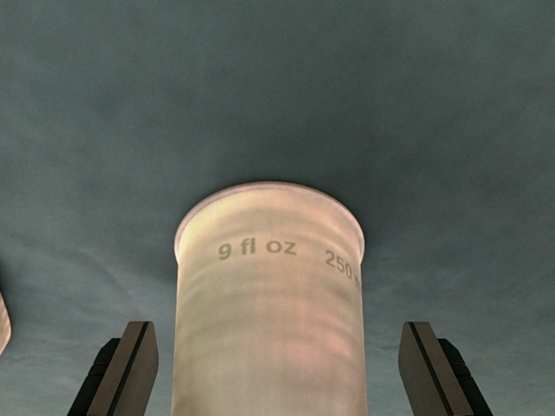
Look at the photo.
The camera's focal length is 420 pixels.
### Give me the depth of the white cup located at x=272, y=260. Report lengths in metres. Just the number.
0.127

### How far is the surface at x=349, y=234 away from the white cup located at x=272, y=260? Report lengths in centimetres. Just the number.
3.8

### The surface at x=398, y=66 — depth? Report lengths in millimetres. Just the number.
119

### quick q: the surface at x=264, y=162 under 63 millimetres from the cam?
No.

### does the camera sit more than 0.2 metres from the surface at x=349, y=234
No.

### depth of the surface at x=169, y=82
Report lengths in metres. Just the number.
0.122

